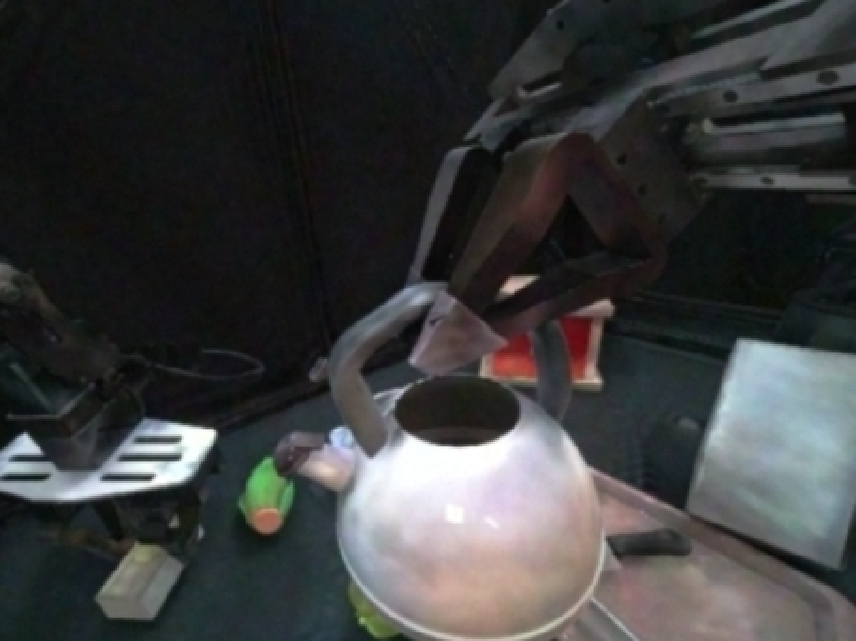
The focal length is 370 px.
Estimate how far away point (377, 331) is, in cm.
13.0
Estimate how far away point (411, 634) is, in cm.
13.9
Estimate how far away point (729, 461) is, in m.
0.26
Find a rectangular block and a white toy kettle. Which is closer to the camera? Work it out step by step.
Rectangular block: pixel (149, 581), depth ≈ 25.8 cm
White toy kettle: pixel (461, 564), depth ≈ 12.3 cm
Compare the depths: 12.3 < 25.8
Closer: white toy kettle
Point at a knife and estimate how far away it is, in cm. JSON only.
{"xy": [670, 540], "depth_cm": 26.3}
